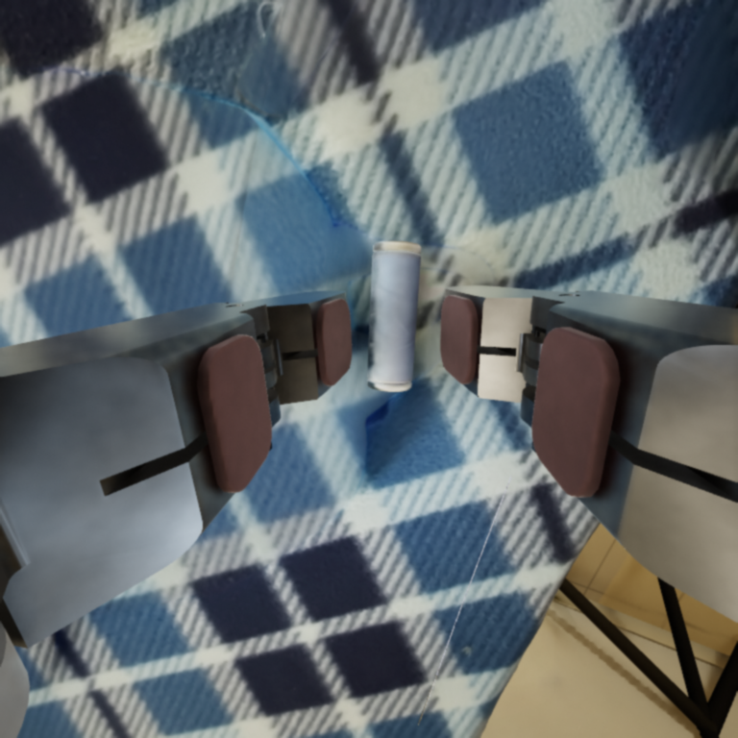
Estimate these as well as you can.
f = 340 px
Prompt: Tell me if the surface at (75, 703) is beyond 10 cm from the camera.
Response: Yes.

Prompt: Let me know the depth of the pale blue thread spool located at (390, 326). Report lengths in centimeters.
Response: 14.3 cm.

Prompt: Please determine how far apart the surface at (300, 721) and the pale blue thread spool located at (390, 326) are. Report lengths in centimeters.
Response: 25.3 cm.

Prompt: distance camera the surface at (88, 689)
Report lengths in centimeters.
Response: 21.7 cm.

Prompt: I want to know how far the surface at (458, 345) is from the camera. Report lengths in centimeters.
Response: 11.9 cm.

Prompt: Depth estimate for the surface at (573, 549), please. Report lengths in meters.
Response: 0.178 m.

